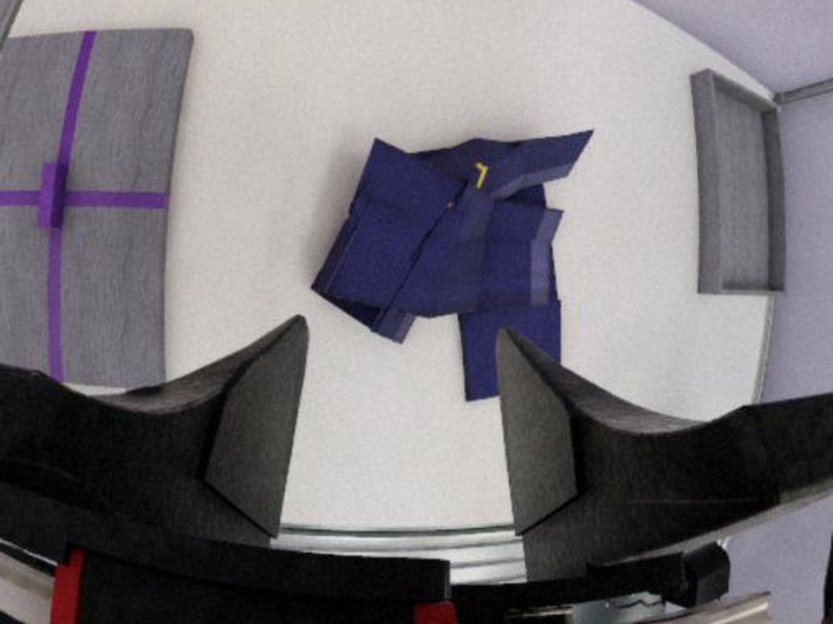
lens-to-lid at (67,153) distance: 32.5 centimeters
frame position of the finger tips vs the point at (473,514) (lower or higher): higher
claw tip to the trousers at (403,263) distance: 22.3 centimeters
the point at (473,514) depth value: 47.1 centimeters
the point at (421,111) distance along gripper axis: 33.0 centimeters
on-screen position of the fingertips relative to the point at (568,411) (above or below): above
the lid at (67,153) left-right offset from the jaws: 32.1 centimeters to the left
